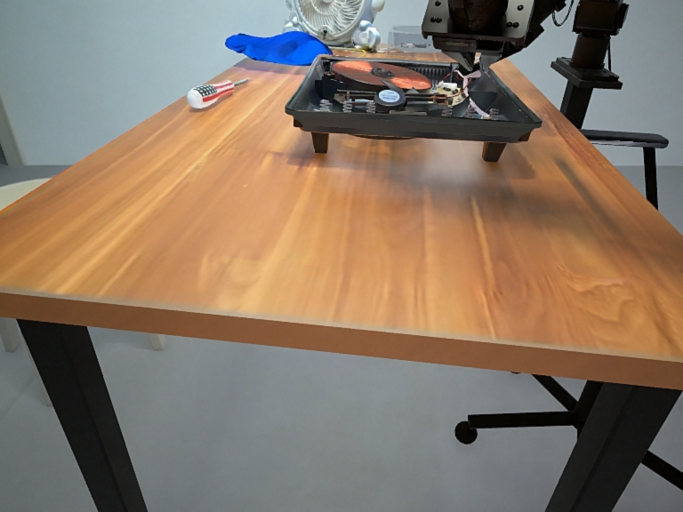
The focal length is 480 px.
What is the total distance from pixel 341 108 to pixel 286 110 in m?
0.086

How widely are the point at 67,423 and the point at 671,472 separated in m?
1.059

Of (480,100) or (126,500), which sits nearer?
(126,500)

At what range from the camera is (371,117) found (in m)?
0.497

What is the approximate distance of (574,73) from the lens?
968 mm

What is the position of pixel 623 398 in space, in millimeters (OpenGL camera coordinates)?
(208, -105, -351)

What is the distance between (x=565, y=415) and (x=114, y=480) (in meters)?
0.887

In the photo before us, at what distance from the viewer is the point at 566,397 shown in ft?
3.473

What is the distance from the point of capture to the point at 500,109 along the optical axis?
61.5cm

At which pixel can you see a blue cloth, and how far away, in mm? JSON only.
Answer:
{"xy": [280, 50], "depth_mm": 946}

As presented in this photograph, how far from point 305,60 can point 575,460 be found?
2.624 feet

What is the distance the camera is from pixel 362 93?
23.66 inches

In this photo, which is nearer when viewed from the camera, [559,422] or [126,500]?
[126,500]

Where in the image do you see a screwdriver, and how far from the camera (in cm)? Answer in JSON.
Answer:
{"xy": [204, 96], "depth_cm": 68.7}

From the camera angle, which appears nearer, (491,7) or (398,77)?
(491,7)

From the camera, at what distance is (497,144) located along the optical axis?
53.6cm

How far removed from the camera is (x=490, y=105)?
653 mm

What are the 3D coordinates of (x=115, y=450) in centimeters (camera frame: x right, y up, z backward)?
(-23.3, -20.0, -49.0)

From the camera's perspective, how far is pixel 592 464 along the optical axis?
0.389 meters
